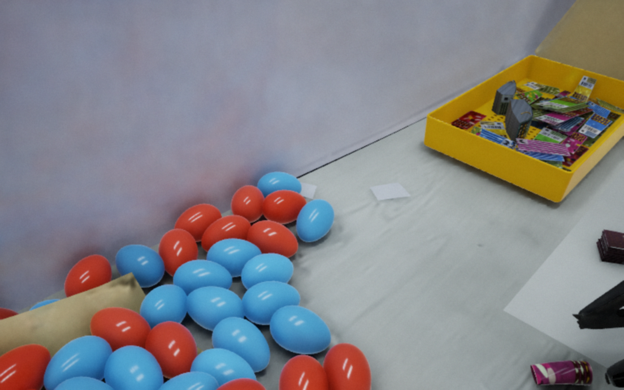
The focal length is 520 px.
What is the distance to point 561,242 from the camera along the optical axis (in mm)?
430

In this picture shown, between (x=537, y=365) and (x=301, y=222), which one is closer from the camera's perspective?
(x=537, y=365)

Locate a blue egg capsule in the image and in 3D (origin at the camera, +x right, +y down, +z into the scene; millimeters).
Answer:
(317, 210), at (4, 12, 411)

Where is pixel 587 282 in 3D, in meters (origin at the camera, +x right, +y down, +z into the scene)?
(0.207, 0.066, 0.394)

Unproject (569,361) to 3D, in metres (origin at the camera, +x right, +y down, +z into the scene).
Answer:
(0.158, 0.102, 0.319)

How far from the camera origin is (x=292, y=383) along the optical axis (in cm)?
28.6

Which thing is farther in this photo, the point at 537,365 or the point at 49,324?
the point at 537,365

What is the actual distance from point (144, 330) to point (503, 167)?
342 mm

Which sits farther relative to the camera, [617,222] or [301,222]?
[617,222]

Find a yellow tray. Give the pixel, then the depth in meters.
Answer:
(440, 129), 0.513 meters

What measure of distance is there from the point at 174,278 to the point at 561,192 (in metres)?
0.332

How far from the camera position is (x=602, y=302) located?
31.1 cm

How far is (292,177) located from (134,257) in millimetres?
151

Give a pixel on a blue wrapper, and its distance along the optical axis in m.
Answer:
(593, 129), 0.561 m

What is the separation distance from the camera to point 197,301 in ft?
1.097

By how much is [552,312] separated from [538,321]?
0.052ft

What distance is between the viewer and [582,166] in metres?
0.460

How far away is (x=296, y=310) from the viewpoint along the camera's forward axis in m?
0.327

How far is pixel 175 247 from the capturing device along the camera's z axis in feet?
1.225

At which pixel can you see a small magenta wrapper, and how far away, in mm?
(574, 374), 314 mm

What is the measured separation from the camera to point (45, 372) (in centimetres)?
27.8
